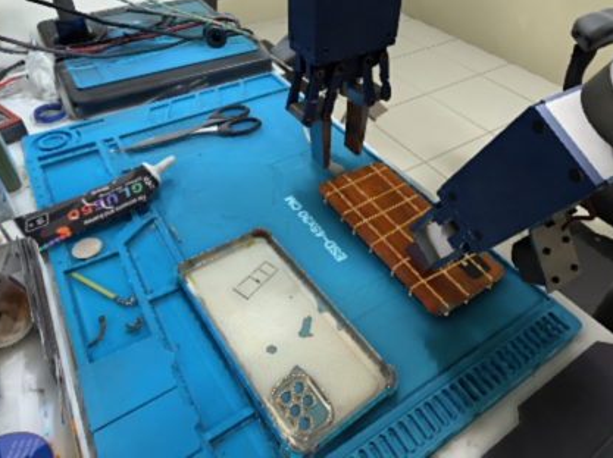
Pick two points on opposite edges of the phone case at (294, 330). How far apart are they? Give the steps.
Physical size ≈ 8.0 cm
Endpoints: (234, 367), (334, 306)
Size in the image = √((334 - 234)² + (367 - 306)²) = 117 px
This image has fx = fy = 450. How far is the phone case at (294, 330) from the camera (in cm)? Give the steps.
Depth = focal length × physical size / size in the image = 450 × 8.0 / 117 = 30.8 cm
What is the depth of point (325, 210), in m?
0.415
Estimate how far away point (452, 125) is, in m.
2.061
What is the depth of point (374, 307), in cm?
33.5
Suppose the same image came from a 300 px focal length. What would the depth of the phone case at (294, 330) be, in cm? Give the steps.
Depth = focal length × physical size / size in the image = 300 × 8.0 / 117 = 20.5 cm
